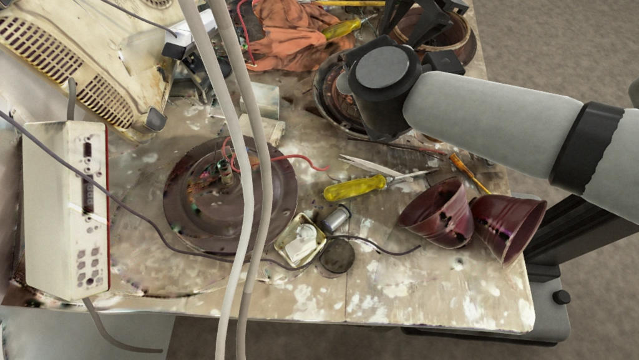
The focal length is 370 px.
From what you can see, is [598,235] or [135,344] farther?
[135,344]

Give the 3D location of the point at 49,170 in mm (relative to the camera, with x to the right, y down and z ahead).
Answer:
(-305, -10, 423)

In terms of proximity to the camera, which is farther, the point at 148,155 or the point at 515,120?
the point at 148,155

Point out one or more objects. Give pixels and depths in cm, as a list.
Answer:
- wire (186,252): 49.3 cm
- maroon cup (516,217): 50.0 cm
- yellow screwdriver (336,192): 57.4 cm
- dark round lid (339,262): 54.1 cm

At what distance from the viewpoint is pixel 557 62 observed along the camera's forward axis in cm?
187.7

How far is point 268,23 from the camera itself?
703 mm

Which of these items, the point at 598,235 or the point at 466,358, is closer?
the point at 598,235

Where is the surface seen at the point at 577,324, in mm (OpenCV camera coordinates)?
(889, 495, 1290)

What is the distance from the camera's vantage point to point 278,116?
648 mm

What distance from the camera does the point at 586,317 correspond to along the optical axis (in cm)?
130.3

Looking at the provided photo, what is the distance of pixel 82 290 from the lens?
41.6 centimetres

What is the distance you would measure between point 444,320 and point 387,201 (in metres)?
0.190

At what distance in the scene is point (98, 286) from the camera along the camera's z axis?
0.431 metres

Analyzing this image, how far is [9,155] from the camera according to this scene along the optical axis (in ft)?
1.589

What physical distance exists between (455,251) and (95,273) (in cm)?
48.3

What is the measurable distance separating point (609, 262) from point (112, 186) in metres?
1.658

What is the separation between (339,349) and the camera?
120.2cm

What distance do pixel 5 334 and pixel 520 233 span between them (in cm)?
75.1
